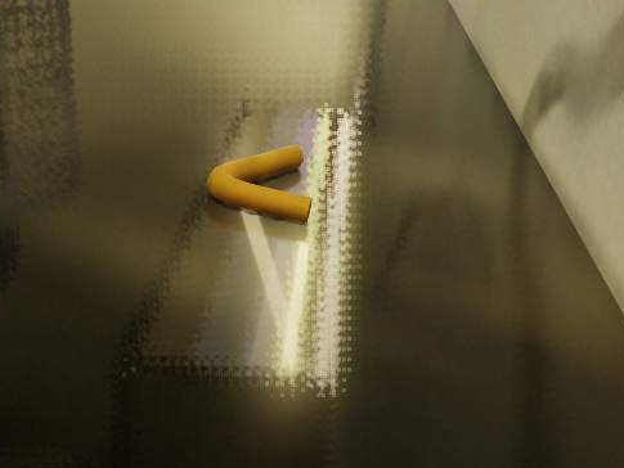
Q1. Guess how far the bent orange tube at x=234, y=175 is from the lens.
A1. Roughly 6.8 inches.

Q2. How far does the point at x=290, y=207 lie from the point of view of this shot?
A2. Roughly 6.4 inches.

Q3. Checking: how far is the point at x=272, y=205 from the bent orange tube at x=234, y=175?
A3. Roughly 0.5 inches.

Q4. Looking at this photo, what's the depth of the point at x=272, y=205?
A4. Roughly 6.5 inches.

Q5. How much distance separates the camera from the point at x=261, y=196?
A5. Roughly 6.5 inches.

